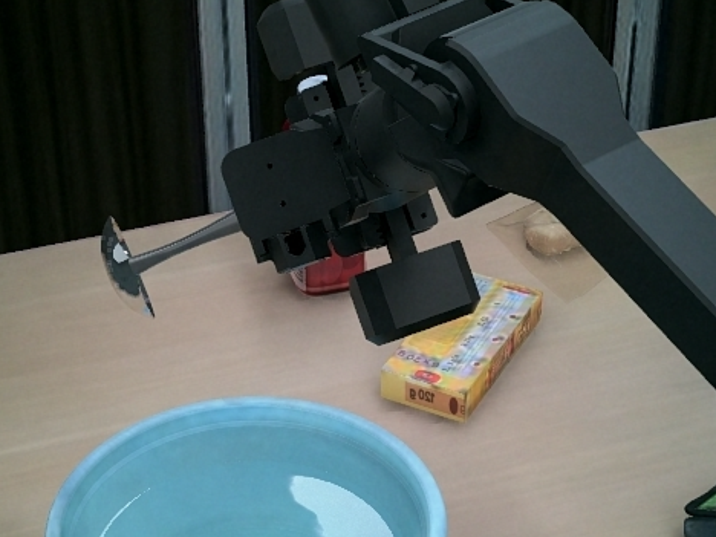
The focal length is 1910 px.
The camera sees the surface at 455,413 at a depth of 1.46m.
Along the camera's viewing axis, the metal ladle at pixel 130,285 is 1.18m out.
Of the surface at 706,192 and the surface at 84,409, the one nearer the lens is the surface at 84,409.
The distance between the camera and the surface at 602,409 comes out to 1.47m.
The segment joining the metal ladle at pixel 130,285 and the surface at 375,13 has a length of 0.36m.
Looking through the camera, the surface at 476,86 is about 0.82m away.
